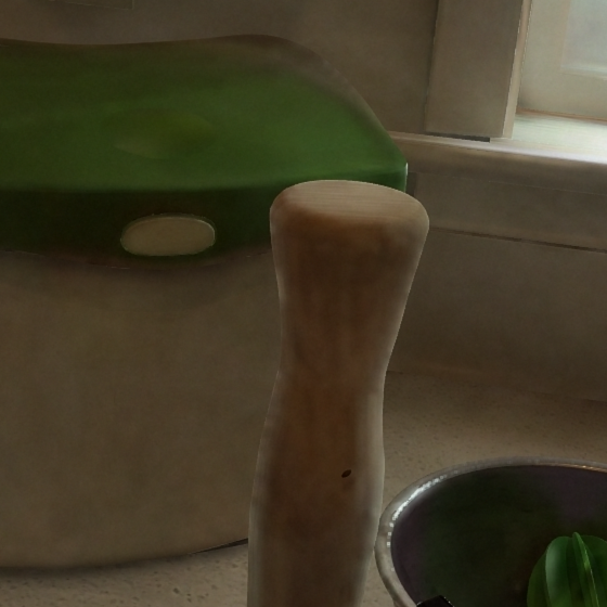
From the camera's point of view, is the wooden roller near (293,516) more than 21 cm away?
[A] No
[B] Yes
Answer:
B
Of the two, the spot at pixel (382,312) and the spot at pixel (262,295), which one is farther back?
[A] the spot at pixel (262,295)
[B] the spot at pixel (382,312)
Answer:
A
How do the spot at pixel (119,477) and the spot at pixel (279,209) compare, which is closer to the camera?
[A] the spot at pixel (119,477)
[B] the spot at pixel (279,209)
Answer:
B
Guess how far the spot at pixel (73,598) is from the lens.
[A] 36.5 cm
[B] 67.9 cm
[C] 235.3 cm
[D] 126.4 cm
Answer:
B
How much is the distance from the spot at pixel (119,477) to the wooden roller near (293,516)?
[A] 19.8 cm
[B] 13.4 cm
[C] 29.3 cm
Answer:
C
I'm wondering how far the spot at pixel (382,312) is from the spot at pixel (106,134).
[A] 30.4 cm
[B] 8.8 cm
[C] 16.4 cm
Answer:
A
